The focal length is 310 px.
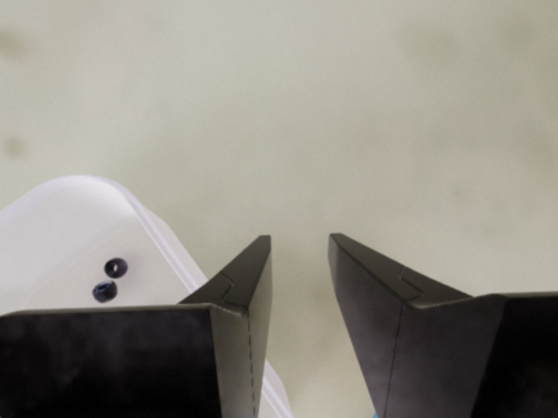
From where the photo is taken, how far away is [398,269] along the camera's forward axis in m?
0.076

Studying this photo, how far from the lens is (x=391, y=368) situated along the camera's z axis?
6.8 cm

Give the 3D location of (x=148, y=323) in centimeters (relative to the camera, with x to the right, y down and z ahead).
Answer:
(-1.5, 1.3, 3.7)

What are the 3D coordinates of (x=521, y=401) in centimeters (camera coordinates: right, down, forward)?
(3.1, 2.4, 4.0)

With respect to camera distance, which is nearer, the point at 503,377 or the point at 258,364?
the point at 503,377

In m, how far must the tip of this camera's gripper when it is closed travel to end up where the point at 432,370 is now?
0.064

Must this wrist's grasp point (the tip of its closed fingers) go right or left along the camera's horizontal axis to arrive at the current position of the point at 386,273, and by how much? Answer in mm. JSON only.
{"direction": "right", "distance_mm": 18}

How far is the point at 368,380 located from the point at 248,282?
42 mm

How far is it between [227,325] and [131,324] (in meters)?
0.013

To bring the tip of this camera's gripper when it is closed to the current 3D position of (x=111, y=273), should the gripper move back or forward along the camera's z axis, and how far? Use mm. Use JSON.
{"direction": "forward", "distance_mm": 68}

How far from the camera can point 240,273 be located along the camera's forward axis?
0.076 metres

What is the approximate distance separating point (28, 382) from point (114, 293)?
15.5 centimetres

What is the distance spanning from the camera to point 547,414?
36 millimetres

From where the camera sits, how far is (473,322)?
0.140 feet

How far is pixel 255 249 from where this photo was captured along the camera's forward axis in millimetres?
93

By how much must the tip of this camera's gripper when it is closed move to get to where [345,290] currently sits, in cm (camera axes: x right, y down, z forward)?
(1.2, 1.0, -2.1)

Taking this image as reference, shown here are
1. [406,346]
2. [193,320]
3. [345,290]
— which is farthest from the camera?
[345,290]

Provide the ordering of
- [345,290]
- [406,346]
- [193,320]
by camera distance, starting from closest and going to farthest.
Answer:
[193,320] → [406,346] → [345,290]

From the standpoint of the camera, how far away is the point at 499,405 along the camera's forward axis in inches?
1.73

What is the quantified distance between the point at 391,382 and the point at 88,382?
58 mm

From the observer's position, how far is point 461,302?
1.77 inches

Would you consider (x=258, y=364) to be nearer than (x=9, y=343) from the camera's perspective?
No

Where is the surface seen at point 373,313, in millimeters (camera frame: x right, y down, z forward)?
(22, 25, 74)

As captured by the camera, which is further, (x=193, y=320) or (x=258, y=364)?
(x=258, y=364)

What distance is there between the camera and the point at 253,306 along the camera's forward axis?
0.066 metres
